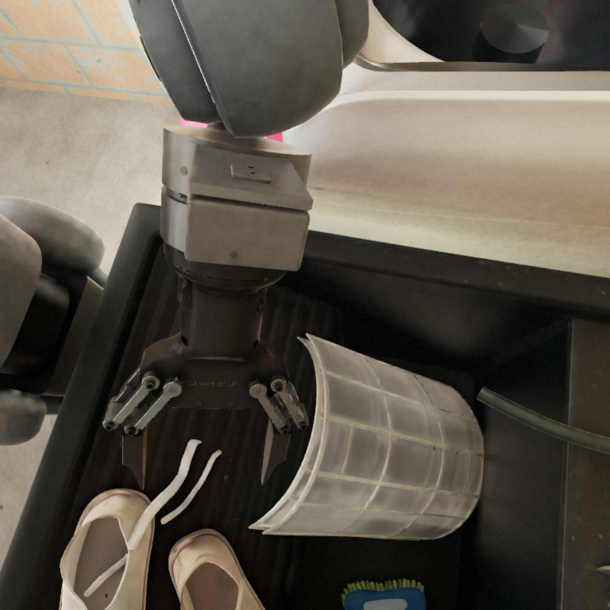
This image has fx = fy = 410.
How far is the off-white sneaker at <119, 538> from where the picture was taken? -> 0.414 m
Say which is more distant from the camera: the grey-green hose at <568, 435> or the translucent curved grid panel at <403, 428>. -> The translucent curved grid panel
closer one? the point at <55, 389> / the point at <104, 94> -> The point at <55, 389>
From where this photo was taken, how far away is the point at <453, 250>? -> 0.504 m
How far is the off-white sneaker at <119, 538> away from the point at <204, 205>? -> 0.414 m
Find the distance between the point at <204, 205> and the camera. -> 0.135 m
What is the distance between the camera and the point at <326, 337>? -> 0.545 m
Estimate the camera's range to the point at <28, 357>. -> 0.461 m
